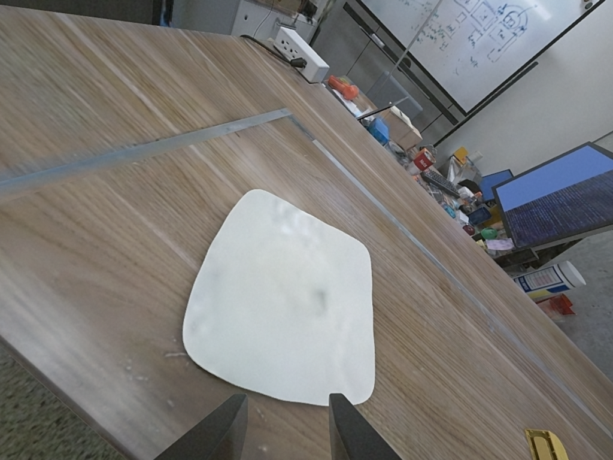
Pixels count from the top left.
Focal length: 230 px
(1) What's the depth of the white power outlet box near 294,42 in this frame? A rough figure will do.
Solution: 58 cm
(2) The white plate near 266,318 and the dark grey keyboard near 437,178: which is further from the camera?
Solution: The dark grey keyboard
(3) Estimate how far from the lens the white wipes canister near 539,284 is. A rough figure will do.
Solution: 95 cm
(4) Which sits closer to the camera, the orange toy near 349,94 or point 424,377, in this frame?
Solution: Point 424,377
(5) I'd like the distance from the camera to point 165,299. A rough figure will do.
Solution: 20 cm
